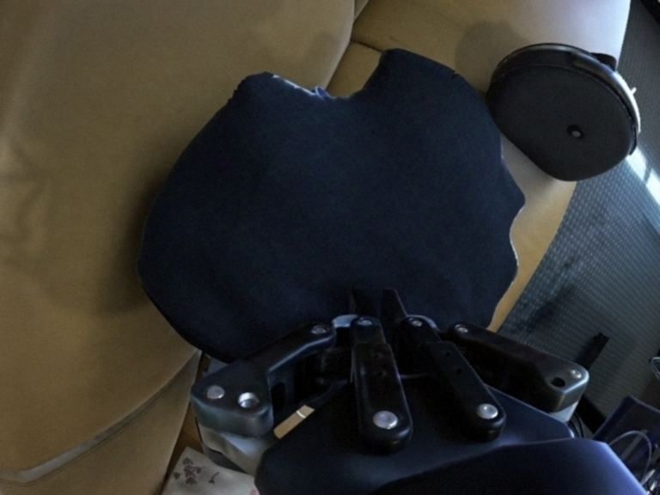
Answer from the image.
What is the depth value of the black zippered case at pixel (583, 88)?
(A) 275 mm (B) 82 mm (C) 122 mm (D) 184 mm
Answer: A
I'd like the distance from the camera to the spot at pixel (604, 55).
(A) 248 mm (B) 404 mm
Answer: A
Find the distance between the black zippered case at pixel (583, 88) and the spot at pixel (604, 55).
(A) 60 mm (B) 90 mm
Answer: A
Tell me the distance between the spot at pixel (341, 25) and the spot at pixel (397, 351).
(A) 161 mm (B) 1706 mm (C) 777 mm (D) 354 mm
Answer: D
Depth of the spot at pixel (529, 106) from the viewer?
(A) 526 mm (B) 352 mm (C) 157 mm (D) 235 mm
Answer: B
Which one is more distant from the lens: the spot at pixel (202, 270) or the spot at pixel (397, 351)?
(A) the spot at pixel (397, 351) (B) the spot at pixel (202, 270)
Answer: B
